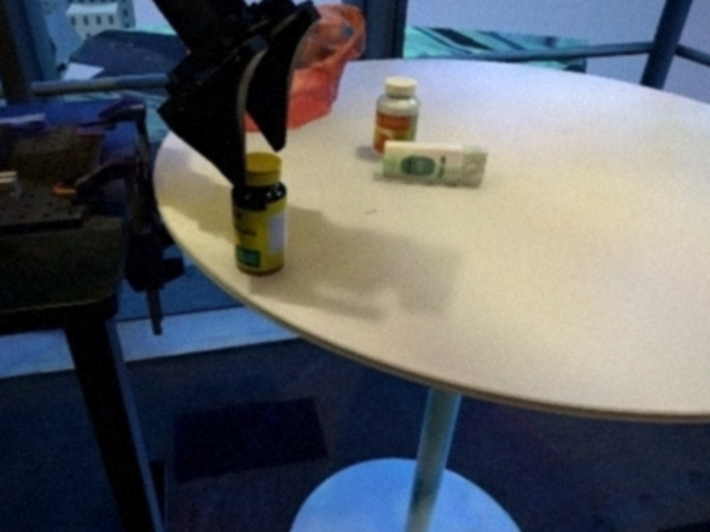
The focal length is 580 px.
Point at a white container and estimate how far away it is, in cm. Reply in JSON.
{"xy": [447, 161], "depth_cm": 68.1}
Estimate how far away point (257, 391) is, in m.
1.858
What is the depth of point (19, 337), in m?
2.086
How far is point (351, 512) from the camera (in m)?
1.485
